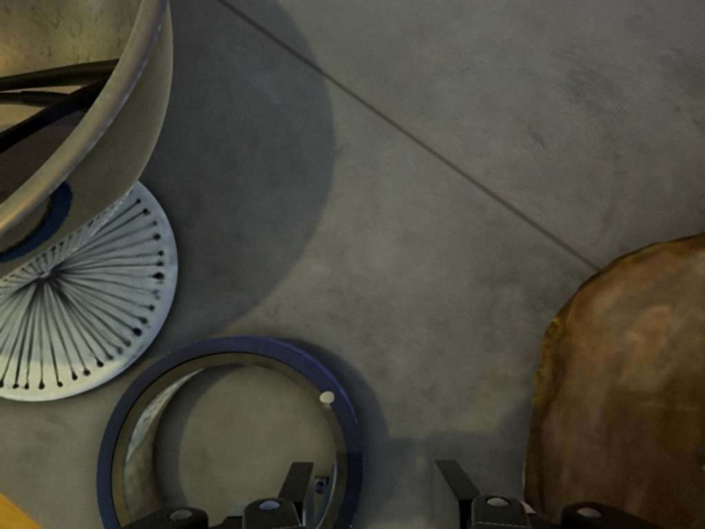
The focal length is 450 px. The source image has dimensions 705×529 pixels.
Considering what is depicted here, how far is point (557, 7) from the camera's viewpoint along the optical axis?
0.215 m

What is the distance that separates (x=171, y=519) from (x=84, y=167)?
8.5 centimetres

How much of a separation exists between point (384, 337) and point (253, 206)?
3.18 inches

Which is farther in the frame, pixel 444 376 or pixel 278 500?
pixel 444 376

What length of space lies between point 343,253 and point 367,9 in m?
0.116

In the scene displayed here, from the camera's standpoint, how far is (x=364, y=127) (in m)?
0.206

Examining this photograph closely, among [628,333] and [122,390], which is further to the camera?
[122,390]

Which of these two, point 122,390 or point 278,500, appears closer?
point 278,500

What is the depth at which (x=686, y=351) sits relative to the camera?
17.8cm

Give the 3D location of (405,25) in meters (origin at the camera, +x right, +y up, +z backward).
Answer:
(0.025, 0.111, -0.212)

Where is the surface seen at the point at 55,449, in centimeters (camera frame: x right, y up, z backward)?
(-12.1, -7.5, -18.5)

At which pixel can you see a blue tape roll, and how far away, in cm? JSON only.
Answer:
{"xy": [133, 432], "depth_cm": 16.3}

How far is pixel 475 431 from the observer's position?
0.619ft

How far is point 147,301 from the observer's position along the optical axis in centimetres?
18.5

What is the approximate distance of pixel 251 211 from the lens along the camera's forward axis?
0.200m

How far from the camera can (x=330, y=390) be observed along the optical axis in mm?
165

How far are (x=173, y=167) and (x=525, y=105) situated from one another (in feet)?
0.529

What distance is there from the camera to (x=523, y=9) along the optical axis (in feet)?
0.704
